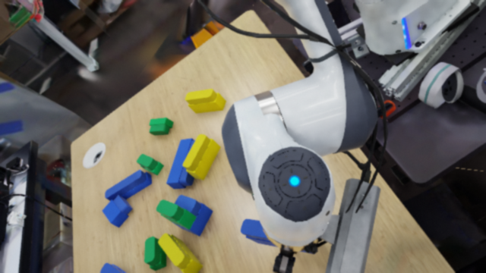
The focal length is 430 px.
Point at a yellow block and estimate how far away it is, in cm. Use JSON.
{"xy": [196, 161], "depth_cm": 101.7}
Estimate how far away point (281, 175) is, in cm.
41.5
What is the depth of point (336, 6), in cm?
119.8
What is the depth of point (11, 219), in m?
1.218
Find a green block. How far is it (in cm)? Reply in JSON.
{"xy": [164, 124], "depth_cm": 120.3}
